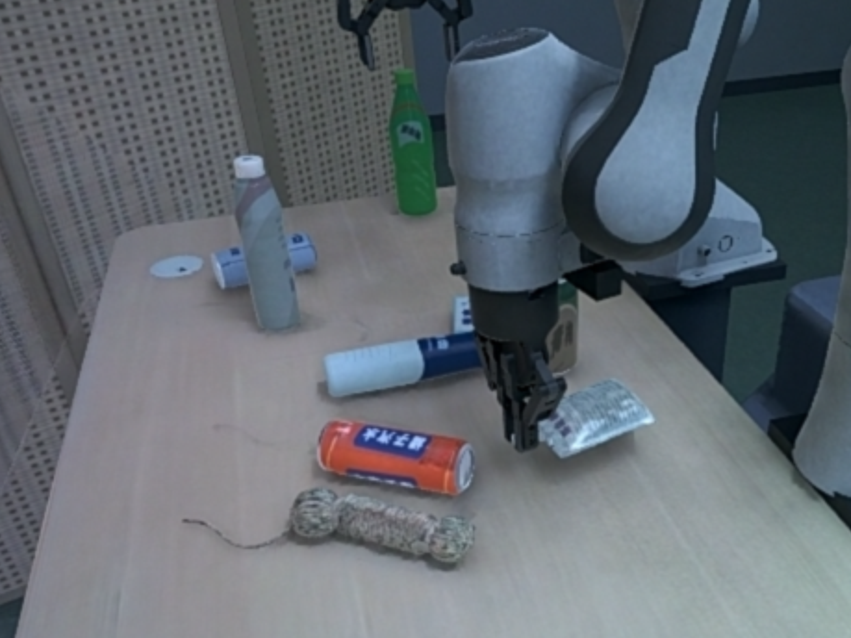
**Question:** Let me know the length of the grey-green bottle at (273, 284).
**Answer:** About 18.9 cm

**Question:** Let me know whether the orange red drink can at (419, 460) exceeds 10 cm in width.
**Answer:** No

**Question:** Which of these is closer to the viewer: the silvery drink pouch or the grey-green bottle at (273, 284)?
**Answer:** The silvery drink pouch

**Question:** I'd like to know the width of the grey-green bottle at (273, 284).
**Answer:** About 5.4 cm

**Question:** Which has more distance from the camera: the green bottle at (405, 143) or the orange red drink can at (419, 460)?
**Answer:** The green bottle

